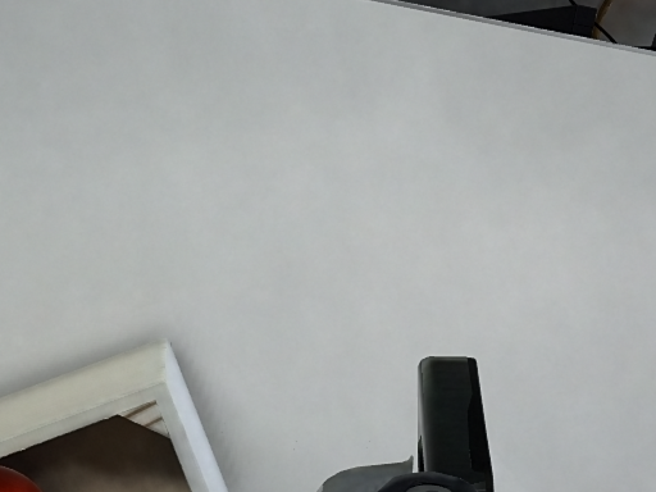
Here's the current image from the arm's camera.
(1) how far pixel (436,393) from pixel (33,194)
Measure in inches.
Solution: Roughly 12.1 in
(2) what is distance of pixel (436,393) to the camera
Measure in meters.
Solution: Roughly 0.151 m
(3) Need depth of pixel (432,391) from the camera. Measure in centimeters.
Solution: Roughly 15.2 cm
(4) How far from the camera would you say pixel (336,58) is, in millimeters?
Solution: Roughly 440 mm
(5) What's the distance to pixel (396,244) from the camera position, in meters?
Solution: Roughly 0.453 m
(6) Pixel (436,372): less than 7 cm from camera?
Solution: No
